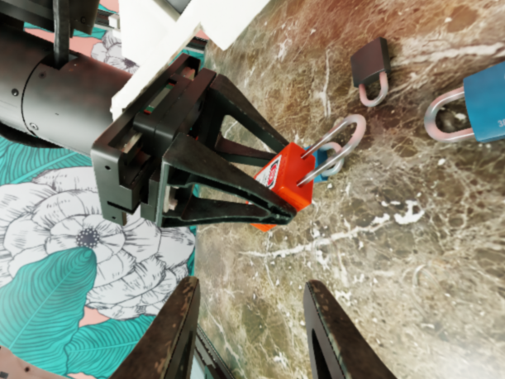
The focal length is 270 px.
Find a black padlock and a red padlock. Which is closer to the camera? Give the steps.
Black padlock: at (375, 51), depth ~ 20.9 cm
Red padlock: at (287, 178), depth ~ 14.8 cm
Depths: 14.8 < 20.9
Closer: red padlock
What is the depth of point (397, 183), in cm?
19.6
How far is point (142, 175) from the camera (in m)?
0.132
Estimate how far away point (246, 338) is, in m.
0.383
